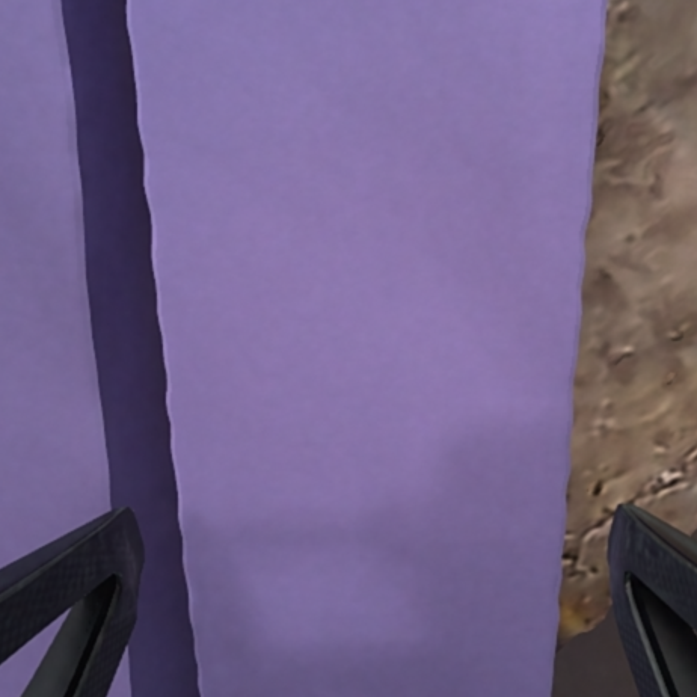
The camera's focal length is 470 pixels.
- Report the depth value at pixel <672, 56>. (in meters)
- About 0.142 meters
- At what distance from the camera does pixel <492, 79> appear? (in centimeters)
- About 9.3 centimeters
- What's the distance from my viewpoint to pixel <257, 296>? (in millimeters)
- About 107 millimeters
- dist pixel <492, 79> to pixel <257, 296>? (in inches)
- About 2.6 inches
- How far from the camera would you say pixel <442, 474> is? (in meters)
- About 0.114 meters
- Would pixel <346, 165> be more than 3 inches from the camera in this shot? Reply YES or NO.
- YES
